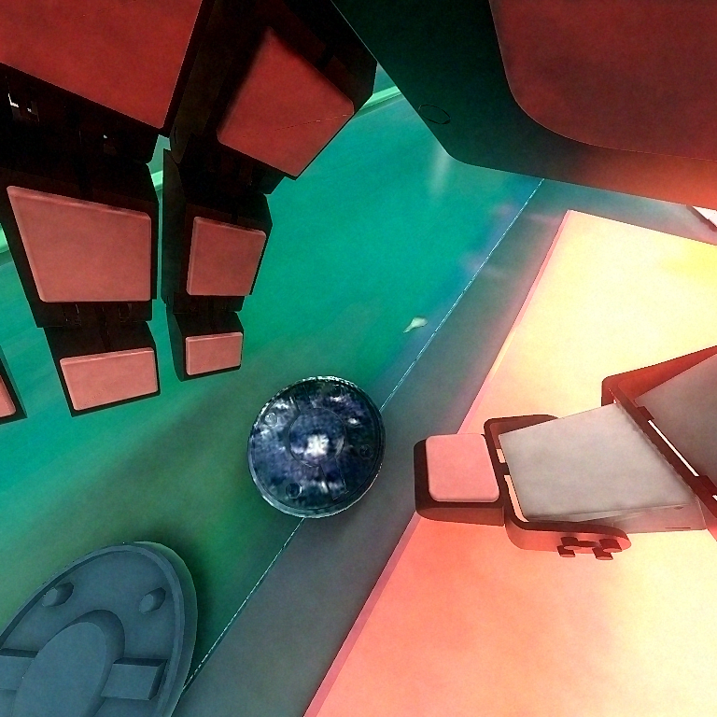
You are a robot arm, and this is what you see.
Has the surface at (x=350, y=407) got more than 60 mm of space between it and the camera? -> yep
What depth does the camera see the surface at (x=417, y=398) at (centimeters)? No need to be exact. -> 16 cm
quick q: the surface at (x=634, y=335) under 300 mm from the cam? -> yep
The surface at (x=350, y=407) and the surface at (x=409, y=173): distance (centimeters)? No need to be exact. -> 37 cm
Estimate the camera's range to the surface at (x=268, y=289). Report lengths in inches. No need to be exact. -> 9 in
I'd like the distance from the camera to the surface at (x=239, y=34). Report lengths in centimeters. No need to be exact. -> 4 cm
